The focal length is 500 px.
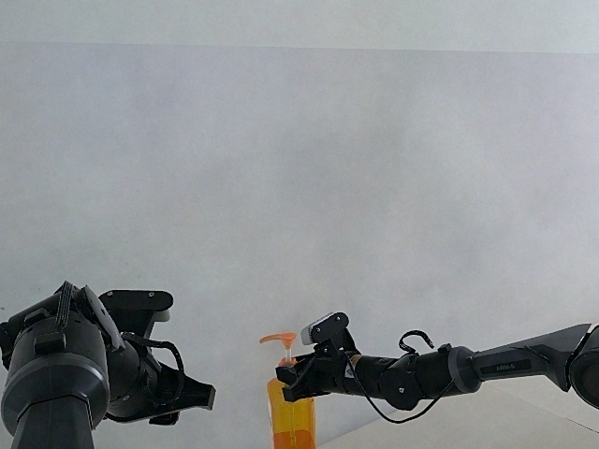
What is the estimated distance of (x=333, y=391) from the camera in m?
0.74

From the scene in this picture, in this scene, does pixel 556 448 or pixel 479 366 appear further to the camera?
pixel 556 448

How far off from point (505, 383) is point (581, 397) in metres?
0.79

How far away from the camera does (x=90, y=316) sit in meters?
0.35

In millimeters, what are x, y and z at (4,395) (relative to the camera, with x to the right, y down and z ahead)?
(-162, 94, 273)

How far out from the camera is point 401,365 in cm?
65.8

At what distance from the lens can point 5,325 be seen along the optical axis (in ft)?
1.14

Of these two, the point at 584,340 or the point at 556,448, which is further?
the point at 556,448

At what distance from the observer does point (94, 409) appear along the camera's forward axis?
28.5 cm

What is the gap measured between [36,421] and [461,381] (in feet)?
1.57

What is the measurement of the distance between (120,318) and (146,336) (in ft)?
0.12

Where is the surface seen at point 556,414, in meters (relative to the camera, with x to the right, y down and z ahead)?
(0.541, 0.401, 1.046)

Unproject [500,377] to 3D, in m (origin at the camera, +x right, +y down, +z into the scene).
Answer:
(0.230, 0.175, 0.568)

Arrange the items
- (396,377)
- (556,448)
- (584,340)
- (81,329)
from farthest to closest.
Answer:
(556,448), (396,377), (584,340), (81,329)

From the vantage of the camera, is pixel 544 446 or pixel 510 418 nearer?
pixel 544 446

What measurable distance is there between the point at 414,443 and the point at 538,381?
414 mm

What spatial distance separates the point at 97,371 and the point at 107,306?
0.719 ft

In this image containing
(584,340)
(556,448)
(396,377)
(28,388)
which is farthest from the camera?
(556,448)

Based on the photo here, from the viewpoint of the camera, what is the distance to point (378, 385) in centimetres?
69.5

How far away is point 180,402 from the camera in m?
0.48

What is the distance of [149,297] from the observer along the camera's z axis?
19.71 inches

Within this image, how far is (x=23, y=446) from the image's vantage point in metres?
0.23

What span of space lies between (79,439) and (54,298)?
5.85 inches
